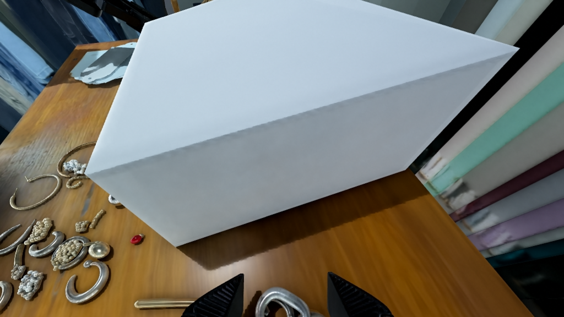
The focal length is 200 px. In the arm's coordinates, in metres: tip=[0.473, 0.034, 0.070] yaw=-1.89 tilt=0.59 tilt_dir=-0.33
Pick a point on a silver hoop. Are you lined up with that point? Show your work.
Silver hoop: pixel (4, 286)
Where the gripper would land: (284, 288)
Error right in the image ≈ -0.244 m
Error up in the image ≈ 0.003 m
Image right, in the arm's axes = (cos(yaw), sin(yaw)) = (cos(-1.89), sin(-1.89)) = (-0.314, -0.949)
Image up, in the arm's axes = (-sin(yaw), cos(yaw)) = (0.949, -0.314)
Move = error right × image right + error up × image up = -0.244 × (-0.314, -0.949) + 0.003 × (0.949, -0.314) = (0.079, 0.231) m
Goal = tip + move = (0.473, 0.034) + (0.079, 0.231) = (0.552, 0.265) m
Length of the move = √(0.079² + 0.231²) = 0.244 m
Lined up (within 0.02 m)? 0.244 ≥ 0.02, so no
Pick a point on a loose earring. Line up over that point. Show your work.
Loose earring: pixel (71, 168)
Where the gripper would land: (284, 288)
Error right in the image ≈ -0.268 m
Error up in the image ≈ 0.127 m
Image right, in the arm's axes = (cos(yaw), sin(yaw)) = (cos(-1.89), sin(-1.89)) = (-0.314, -0.949)
Image up, in the arm's axes = (-sin(yaw), cos(yaw)) = (0.949, -0.314)
Move = error right × image right + error up × image up = -0.268 × (-0.314, -0.949) + 0.127 × (0.949, -0.314) = (0.205, 0.214) m
Goal = tip + move = (0.473, 0.034) + (0.205, 0.214) = (0.678, 0.248) m
Length of the move = √(0.205² + 0.214²) = 0.296 m
Already lined up (within 0.02 m)? 0.296 ≥ 0.02, so no
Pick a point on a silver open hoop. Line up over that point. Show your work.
Silver open hoop: pixel (58, 237)
Where the gripper would land: (284, 288)
Error right in the image ≈ -0.225 m
Error up in the image ≈ 0.044 m
Image right, in the arm's axes = (cos(yaw), sin(yaw)) = (cos(-1.89), sin(-1.89)) = (-0.314, -0.949)
Image up, in the arm's axes = (-sin(yaw), cos(yaw)) = (0.949, -0.314)
Move = error right × image right + error up × image up = -0.225 × (-0.314, -0.949) + 0.044 × (0.949, -0.314) = (0.112, 0.200) m
Goal = tip + move = (0.473, 0.034) + (0.112, 0.200) = (0.585, 0.234) m
Length of the move = √(0.112² + 0.200²) = 0.229 m
Already lined up (within 0.02 m)? 0.229 ≥ 0.02, so no
